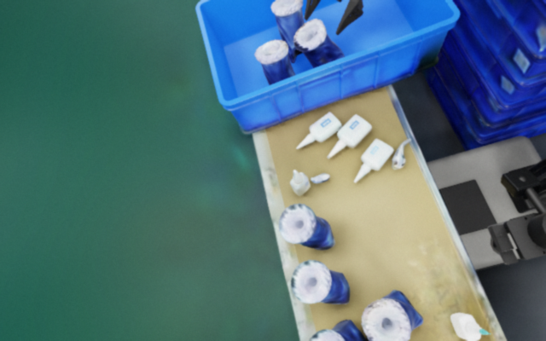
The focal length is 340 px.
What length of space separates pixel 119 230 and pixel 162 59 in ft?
1.957

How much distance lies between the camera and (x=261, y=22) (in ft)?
3.518

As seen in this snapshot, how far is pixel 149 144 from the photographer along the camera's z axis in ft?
3.479

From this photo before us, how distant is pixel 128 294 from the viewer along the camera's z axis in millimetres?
912

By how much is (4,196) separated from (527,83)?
1757 millimetres

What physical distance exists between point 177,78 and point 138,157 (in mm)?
293

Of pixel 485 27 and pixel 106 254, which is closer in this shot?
pixel 106 254

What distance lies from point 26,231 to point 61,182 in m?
0.181

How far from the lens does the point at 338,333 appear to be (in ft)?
2.082

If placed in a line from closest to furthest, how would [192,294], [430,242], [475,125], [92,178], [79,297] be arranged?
[430,242] → [192,294] → [79,297] → [92,178] → [475,125]

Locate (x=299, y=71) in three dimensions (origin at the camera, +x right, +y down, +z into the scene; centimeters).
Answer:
(8.2, -30.2, 102.1)

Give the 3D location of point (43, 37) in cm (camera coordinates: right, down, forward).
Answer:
(-91.3, -53.0, 133.5)

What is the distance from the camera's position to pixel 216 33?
3.474 ft

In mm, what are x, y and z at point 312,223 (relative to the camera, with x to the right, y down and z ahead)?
(83, 112, 705)

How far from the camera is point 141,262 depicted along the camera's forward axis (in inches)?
36.82

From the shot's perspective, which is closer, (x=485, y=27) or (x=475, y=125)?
(x=485, y=27)

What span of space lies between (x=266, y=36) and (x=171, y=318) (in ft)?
2.896

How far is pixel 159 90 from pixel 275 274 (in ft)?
2.337

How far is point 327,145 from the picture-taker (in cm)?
93.2

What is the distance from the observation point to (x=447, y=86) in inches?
63.23

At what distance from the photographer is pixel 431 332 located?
73.8cm

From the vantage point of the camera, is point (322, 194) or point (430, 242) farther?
point (322, 194)

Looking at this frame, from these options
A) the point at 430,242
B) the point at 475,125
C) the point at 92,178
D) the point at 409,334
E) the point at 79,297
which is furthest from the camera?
the point at 475,125
